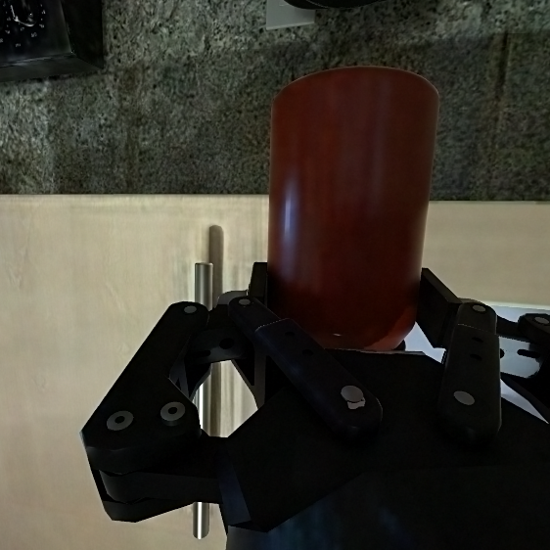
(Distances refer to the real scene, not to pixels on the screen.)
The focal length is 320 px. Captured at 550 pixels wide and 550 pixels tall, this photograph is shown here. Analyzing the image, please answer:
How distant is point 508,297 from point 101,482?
23.8cm

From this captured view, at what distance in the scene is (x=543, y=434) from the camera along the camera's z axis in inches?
2.77

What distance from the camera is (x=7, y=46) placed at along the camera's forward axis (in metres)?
0.563

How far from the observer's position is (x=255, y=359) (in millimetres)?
100

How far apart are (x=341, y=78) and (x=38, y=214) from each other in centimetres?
29.3

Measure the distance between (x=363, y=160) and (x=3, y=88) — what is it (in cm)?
86.5

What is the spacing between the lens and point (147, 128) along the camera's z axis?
1.931ft

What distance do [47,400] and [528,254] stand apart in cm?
41.8

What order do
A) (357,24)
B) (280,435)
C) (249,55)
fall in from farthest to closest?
(249,55)
(357,24)
(280,435)

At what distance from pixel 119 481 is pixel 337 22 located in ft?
1.960

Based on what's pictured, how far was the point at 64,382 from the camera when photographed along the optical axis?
303 mm

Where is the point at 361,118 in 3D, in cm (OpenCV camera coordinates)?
(3.0, -5.4, 11.5)

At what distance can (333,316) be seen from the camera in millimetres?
126

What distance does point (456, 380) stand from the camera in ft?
0.246

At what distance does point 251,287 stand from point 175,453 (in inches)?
2.83

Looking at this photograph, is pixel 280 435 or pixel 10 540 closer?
pixel 280 435

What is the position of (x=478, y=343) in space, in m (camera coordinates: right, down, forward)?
(0.056, 0.019, 0.088)

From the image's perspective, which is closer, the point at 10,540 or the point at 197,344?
the point at 197,344

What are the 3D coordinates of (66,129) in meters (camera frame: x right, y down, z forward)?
(-0.400, -0.276, 0.639)

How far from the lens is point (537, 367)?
0.109m

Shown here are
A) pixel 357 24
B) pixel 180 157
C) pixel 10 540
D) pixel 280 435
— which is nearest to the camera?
pixel 280 435

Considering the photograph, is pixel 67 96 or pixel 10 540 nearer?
pixel 10 540

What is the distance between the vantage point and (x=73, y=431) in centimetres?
30.5
